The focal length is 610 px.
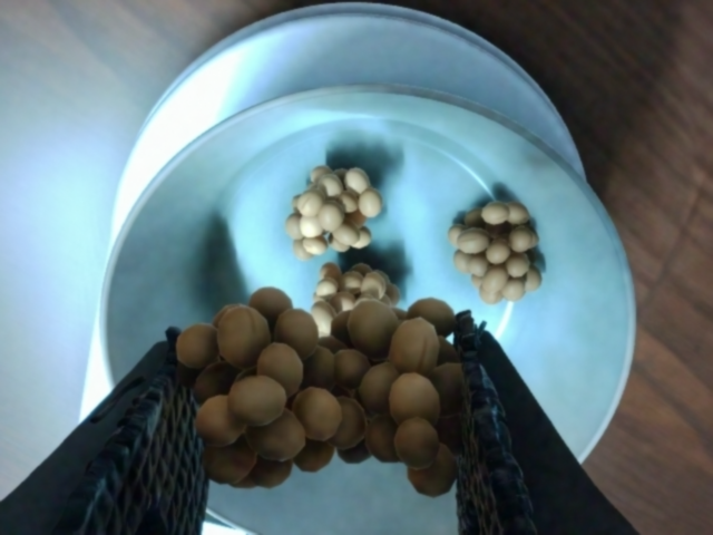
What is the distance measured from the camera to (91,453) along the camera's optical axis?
6.8 cm

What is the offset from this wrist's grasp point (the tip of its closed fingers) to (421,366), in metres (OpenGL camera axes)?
(0.013, 0.003, 0.018)

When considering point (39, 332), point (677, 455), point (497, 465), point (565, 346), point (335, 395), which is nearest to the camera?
point (497, 465)

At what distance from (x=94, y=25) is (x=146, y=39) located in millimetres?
17

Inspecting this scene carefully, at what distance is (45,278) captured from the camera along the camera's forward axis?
0.224m

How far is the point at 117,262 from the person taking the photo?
0.129 metres

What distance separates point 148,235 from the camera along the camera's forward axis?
0.136 m

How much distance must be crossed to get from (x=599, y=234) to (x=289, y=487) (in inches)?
4.17

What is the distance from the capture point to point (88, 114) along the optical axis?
20.2 cm

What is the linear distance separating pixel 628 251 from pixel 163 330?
0.534 feet

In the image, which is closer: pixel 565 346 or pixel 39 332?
pixel 565 346

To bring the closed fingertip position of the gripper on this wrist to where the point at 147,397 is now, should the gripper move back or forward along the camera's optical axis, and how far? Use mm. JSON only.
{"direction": "back", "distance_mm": 22}

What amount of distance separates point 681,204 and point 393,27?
126 mm

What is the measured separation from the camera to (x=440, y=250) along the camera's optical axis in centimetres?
17.5

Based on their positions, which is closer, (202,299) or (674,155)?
(202,299)

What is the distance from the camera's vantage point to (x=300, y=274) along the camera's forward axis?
17.8cm

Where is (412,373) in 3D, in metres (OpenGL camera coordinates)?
(0.007, -0.013, -0.076)

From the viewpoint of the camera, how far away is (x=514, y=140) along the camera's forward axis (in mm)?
125

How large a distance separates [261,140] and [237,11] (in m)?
0.068

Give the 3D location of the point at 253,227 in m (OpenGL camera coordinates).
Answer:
(-0.029, 0.011, -0.172)

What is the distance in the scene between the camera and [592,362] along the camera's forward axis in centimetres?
14.8

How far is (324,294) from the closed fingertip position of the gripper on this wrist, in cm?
6.4

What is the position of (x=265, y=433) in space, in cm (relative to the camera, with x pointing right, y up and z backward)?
(-1.1, -2.0, -7.4)

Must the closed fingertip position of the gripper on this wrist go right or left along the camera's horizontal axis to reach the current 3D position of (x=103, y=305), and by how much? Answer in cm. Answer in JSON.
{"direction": "left", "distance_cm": 5.0}

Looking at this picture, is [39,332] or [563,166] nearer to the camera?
[563,166]

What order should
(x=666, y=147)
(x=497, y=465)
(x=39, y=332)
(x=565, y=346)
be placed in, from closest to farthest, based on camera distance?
1. (x=497, y=465)
2. (x=565, y=346)
3. (x=666, y=147)
4. (x=39, y=332)

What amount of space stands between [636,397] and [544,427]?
7.89 inches
